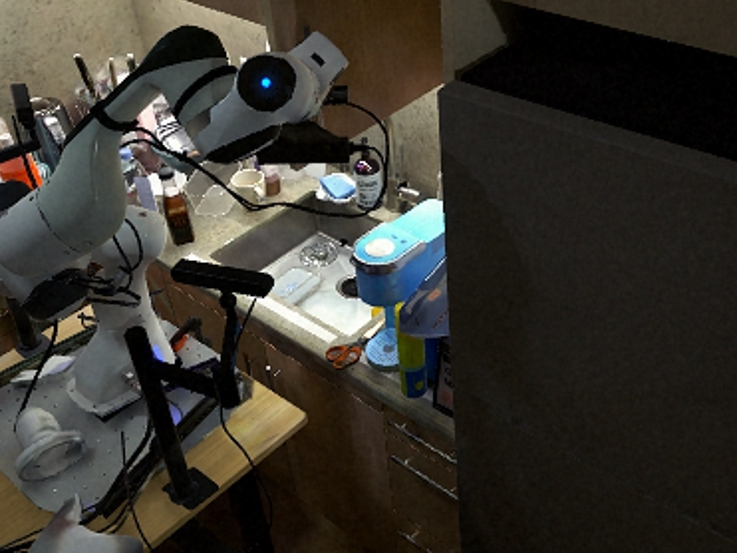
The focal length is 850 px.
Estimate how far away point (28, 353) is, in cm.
190.0
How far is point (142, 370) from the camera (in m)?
1.340
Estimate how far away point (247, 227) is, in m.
2.356
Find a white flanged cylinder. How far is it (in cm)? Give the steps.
Pixel: (46, 448)
Edges: (19, 444), (86, 444)
Span in pixels = 86 − 19 = 67 px
True span ≈ 12.1 cm
Depth = focal length × true span ÷ span in pixels = 850 × 12.1 ÷ 67 = 153.5 cm
